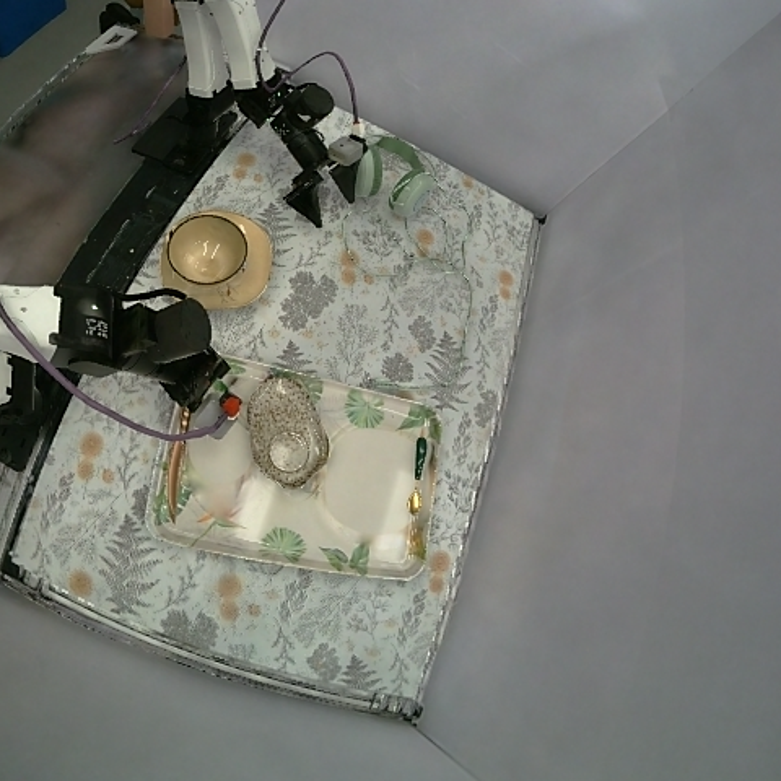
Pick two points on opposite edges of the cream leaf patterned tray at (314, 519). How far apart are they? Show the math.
Real span: about 30.3 cm
Edges: (279, 564), (317, 377)
Span in the image = sqrt((317 - 279)^2 + (564 - 377)^2) = 191 px
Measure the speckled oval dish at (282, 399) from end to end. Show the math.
Real span: about 17.6 cm
Edges: (262, 380), (305, 484)
Span in the image = sqrt((305 - 262)^2 + (484 - 380)^2) = 113 px
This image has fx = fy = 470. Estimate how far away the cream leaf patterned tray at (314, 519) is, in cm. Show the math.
Distance = focal length * real span / span in the image = 470 * 30.3 / 191 = 74.6 cm
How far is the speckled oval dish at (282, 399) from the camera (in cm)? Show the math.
Distance = focal length * real span / span in the image = 470 * 17.6 / 113 = 73.2 cm
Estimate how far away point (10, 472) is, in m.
0.538
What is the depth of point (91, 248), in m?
0.667
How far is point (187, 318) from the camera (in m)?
0.427
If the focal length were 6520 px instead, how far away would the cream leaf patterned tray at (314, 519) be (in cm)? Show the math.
Distance = focal length * real span / span in the image = 6520 * 30.3 / 191 = 1034.3 cm
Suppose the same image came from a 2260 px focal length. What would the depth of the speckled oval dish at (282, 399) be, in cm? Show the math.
Distance = focal length * real span / span in the image = 2260 * 17.6 / 113 = 352.0 cm
